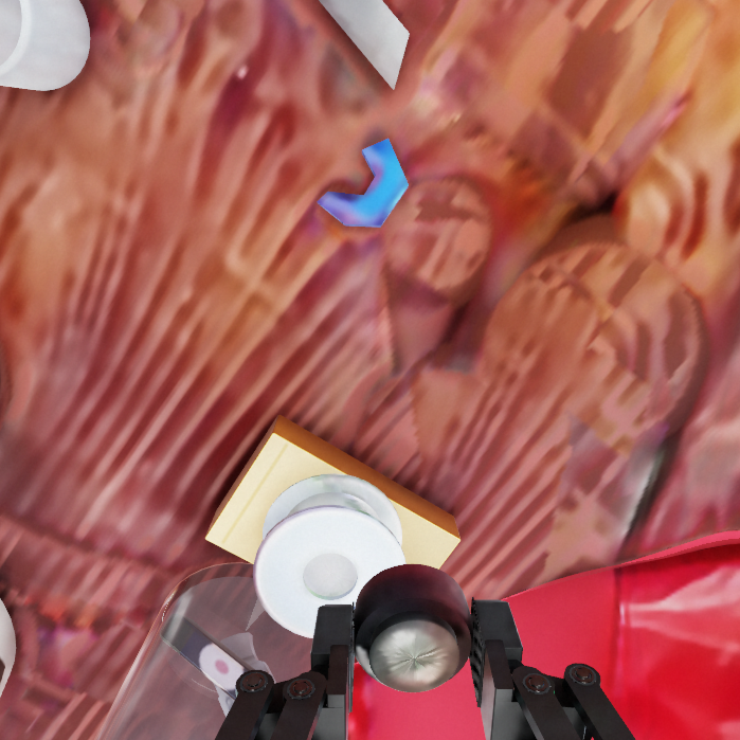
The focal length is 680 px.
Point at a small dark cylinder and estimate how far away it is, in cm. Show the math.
Position in the image: (410, 650)
Opposite edges: (413, 564), (413, 692)
Span in pixels = 692 - 564 = 128 px
Real span: about 2.9 cm
Depth = focal length * real span / span in pixels = 680 * 2.9 / 128 = 15.4 cm
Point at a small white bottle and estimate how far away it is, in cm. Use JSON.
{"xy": [47, 35], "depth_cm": 19.9}
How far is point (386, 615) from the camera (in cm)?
15.8
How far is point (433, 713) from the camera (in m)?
0.312
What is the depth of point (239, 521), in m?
0.268
